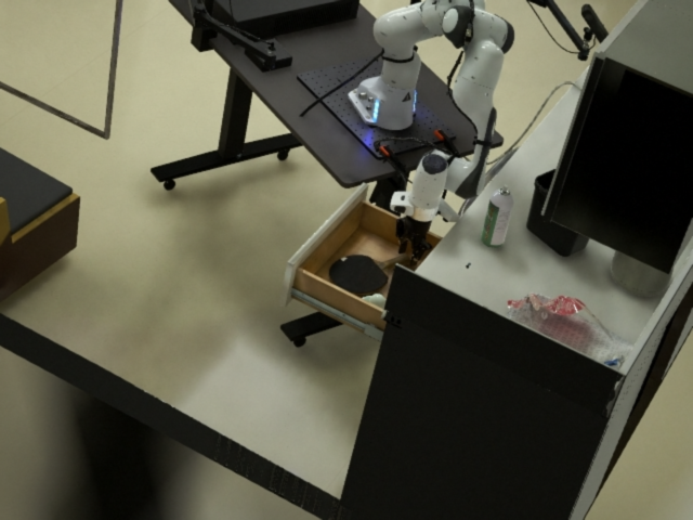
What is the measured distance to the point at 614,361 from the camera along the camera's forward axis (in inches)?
153.31

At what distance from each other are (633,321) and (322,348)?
51.18 inches

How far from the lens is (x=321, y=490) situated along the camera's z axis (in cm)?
454.1

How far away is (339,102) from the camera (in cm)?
483.0

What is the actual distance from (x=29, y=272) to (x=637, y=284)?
6.524 feet

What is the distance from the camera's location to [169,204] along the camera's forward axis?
5589 millimetres

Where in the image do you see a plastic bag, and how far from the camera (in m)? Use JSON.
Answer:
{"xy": [525, 308], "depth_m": 3.999}

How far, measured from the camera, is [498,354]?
3942 millimetres

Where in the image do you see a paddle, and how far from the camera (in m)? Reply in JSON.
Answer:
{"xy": [345, 273], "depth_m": 4.363}

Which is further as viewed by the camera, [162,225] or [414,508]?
[162,225]

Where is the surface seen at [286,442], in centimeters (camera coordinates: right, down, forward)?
(-18.5, 56.1, 481.5)

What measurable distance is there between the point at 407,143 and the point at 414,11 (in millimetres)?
413

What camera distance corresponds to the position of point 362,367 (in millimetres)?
5124

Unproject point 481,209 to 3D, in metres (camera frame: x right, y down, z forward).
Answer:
(0.382, -0.143, 4.441)

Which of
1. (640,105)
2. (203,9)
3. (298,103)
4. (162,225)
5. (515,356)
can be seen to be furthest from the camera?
(162,225)

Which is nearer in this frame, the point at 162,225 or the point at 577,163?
the point at 577,163

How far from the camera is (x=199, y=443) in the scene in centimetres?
469.4

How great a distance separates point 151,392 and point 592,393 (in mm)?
1584

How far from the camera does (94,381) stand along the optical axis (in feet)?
15.683
